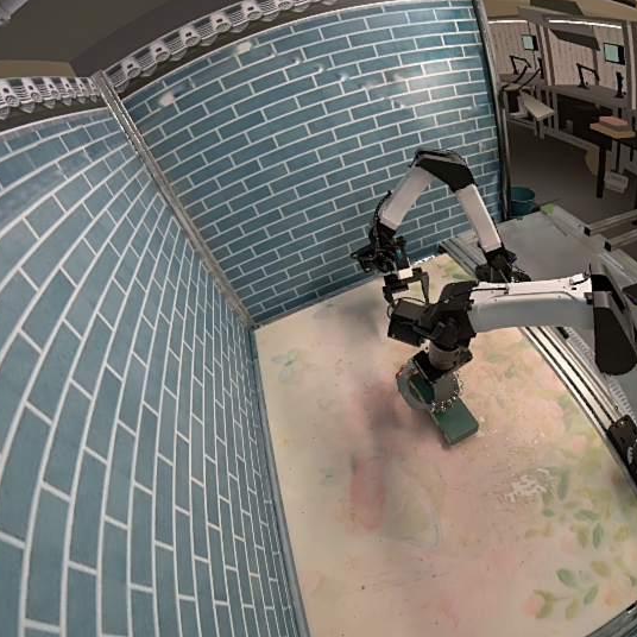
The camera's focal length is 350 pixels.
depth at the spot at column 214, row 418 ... 63.0 cm
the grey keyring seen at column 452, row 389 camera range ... 66.8 cm
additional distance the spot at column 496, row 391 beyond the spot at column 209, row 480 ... 20.2 cm
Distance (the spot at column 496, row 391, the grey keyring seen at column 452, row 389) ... 13.4 cm
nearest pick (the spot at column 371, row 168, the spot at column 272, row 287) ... the spot at column 371, row 168
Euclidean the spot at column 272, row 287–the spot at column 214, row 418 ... 58.9 cm
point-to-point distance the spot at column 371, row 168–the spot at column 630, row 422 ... 92.9 cm
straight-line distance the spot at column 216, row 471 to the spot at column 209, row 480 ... 3.9 cm
